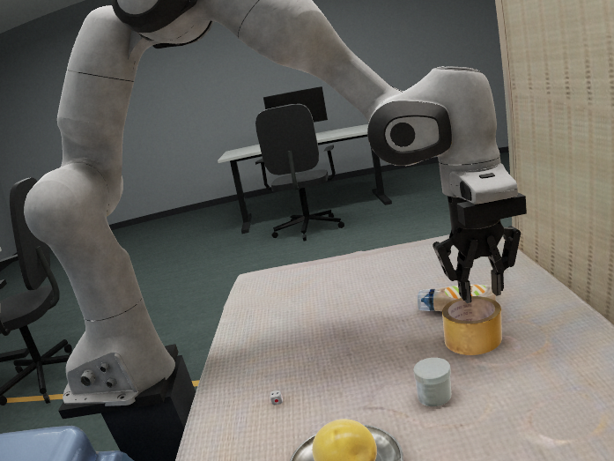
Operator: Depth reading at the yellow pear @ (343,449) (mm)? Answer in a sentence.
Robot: The distance between the camera and the yellow pear @ (343,449) comes out to 477 mm.
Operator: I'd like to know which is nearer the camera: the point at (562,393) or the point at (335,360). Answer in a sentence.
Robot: Between the point at (562,393) and the point at (335,360), the one more in the foreground is the point at (562,393).
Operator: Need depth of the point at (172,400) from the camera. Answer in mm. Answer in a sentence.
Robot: The estimated depth of the point at (172,400) from the camera is 762 mm.
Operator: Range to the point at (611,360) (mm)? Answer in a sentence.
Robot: The distance between the camera and the point at (611,360) comes out to 592 mm.
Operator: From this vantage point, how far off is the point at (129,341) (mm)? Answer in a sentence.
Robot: Relative to the camera, the point at (129,341) sits at a depth of 750 mm.
